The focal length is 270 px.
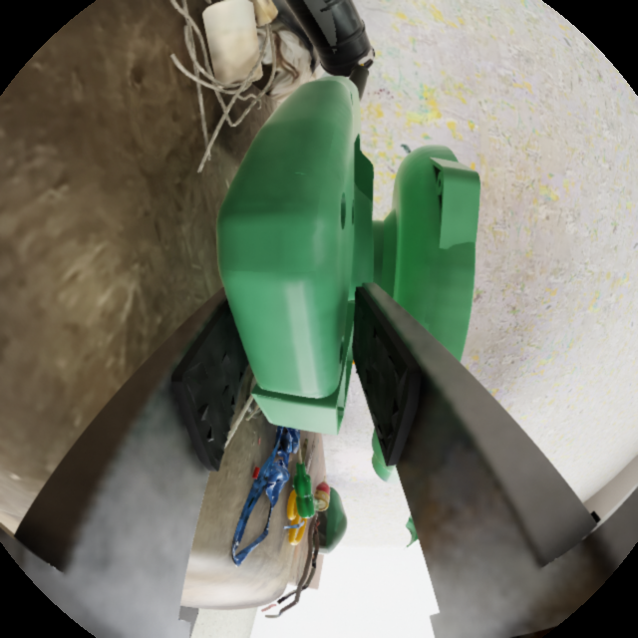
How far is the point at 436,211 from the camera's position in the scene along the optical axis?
0.267ft

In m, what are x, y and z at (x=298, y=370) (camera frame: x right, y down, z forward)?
(-0.005, 0.013, 0.066)

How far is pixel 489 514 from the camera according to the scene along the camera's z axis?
0.68 inches

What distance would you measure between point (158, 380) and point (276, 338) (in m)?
0.03

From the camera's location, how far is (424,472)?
1.32 inches

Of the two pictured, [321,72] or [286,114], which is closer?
[286,114]

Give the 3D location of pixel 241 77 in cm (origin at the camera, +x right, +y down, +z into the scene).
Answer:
(-3.8, -11.9, 9.0)

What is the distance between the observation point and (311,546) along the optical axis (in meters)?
0.35

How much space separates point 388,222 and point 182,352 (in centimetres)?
12.5

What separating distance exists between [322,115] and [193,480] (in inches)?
3.33

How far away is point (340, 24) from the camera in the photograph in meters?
0.09

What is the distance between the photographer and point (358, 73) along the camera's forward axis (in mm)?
131

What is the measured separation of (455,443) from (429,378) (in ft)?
0.03

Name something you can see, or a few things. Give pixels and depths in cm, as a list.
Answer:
- electrical cables (307,561): 32.5 cm
- green handled screwdriver (306,493): 25.6 cm
- green blower housing (312,258): 4.8 cm

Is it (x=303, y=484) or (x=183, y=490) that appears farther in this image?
(x=303, y=484)

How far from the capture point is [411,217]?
9.1 cm

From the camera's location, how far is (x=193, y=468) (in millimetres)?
38

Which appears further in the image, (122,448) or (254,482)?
(254,482)
